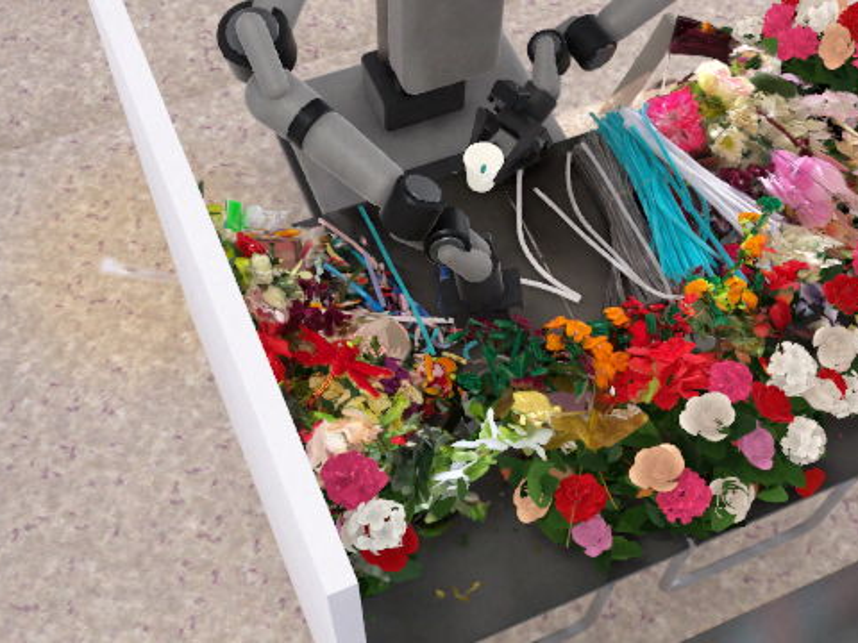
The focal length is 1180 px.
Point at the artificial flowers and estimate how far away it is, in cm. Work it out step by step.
Position in the image: (669, 447)
Edge pixels: (513, 496), (845, 384)
Size in the image = √((845 - 513)² + (496 - 384)²) = 350 px
Real size ≈ 42.4 cm
Distance from the camera = focal length × real size / size in the image = 1180 × 42.4 / 350 = 142.9 cm
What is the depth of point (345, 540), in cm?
121.8
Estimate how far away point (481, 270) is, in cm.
142.8
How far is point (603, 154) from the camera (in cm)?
171.0
